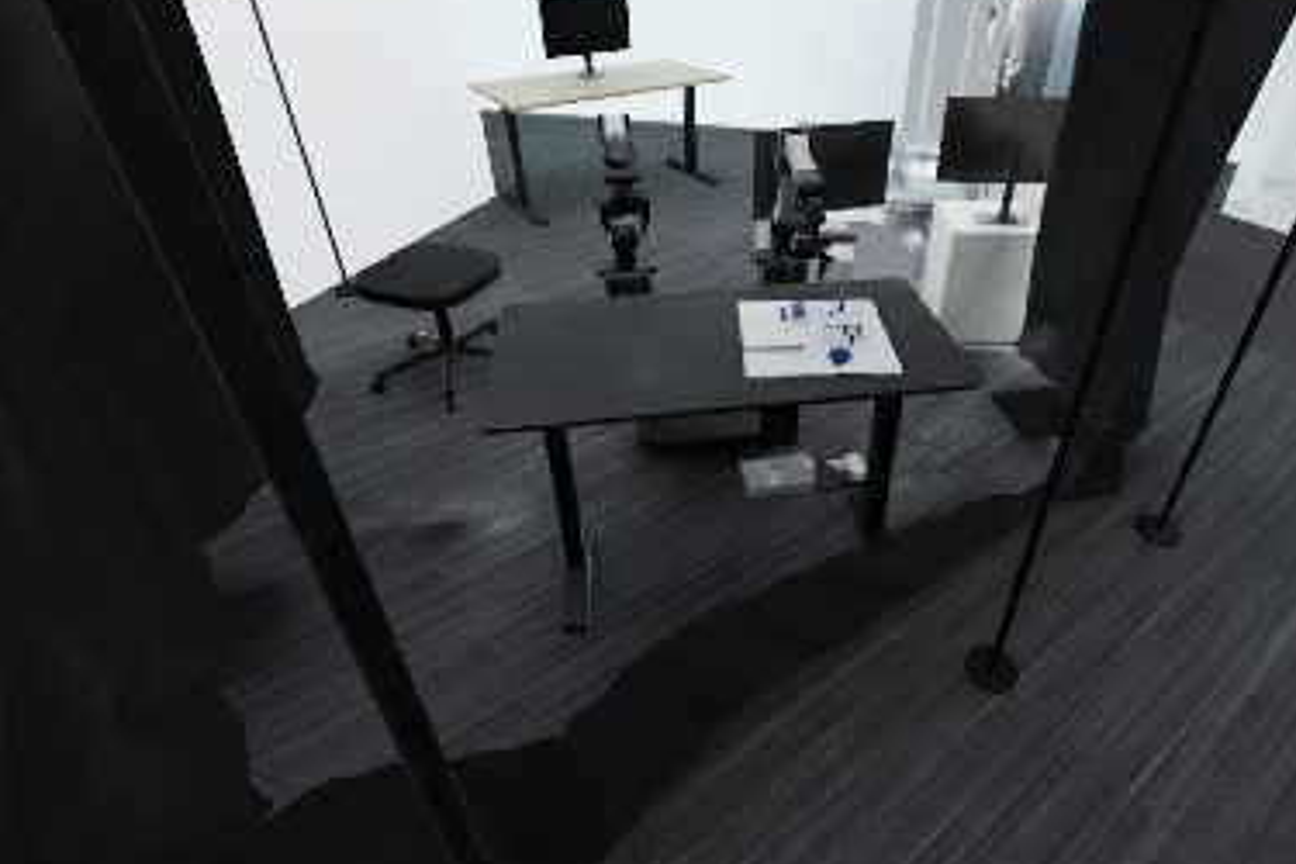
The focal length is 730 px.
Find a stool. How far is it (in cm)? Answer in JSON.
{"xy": [464, 271], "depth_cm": 286.1}
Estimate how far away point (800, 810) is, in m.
1.644
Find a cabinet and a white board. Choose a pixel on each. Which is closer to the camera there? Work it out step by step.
Cabinet: pixel (945, 274), depth ≈ 316.4 cm
White board: pixel (768, 336), depth ≈ 188.3 cm
Comparison: 188.3 < 316.4
Closer: white board
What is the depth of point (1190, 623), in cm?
207.4
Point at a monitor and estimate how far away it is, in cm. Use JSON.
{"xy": [1010, 150], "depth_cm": 294.9}
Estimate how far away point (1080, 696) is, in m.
1.884
